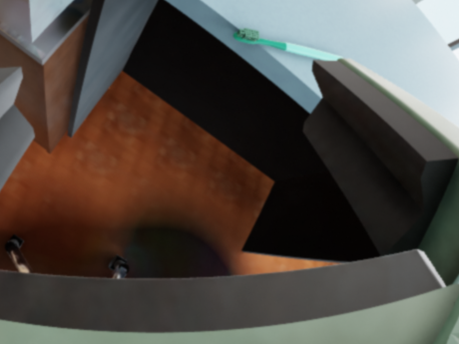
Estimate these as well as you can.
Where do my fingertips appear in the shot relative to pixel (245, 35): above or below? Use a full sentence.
In the shot, the fingertips are below pixel (245, 35).
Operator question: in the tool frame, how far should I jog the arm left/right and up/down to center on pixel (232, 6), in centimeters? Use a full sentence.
The in-plane displacement from the gripper axis to pixel (232, 6) amounts to 7.2 centimeters to the right and 1.7 centimeters down.
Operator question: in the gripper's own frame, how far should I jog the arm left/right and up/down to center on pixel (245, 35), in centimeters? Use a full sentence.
The alignment correction needed for pixel (245, 35) in the end effector's frame is 8.0 centimeters to the right and 4.2 centimeters down.
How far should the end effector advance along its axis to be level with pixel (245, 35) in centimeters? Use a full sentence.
The approach-axis offset between the TCP and pixel (245, 35) is 26.0 centimeters.
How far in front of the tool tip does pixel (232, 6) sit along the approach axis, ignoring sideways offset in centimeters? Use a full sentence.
Along where the gripper points, the separation between its tips and pixel (232, 6) is 30.1 centimeters.
